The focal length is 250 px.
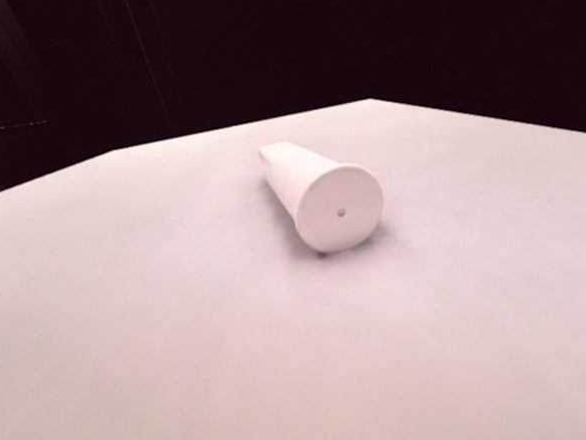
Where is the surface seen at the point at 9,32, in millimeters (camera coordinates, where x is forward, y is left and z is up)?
(824, 993, 648)

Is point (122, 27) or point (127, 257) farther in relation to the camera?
point (122, 27)

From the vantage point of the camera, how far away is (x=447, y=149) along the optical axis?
14.3cm

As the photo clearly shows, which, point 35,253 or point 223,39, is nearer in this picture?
point 35,253

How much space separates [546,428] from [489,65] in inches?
56.34

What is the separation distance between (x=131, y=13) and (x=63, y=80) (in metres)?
0.42

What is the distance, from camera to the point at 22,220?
15.8 cm

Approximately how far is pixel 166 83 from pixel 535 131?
47.07 inches

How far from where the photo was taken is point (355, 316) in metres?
0.05

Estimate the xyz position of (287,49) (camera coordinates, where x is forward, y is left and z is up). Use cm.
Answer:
(102.7, 3.0, 66.9)

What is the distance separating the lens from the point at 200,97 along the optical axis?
1009 mm

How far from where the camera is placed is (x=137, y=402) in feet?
0.14

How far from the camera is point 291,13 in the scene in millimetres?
966

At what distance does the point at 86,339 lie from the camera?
0.06 metres

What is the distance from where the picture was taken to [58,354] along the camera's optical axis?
0.177ft

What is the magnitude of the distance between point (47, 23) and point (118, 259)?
1.44 meters

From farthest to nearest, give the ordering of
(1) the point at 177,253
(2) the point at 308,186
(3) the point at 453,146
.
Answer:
(3) the point at 453,146 → (1) the point at 177,253 → (2) the point at 308,186
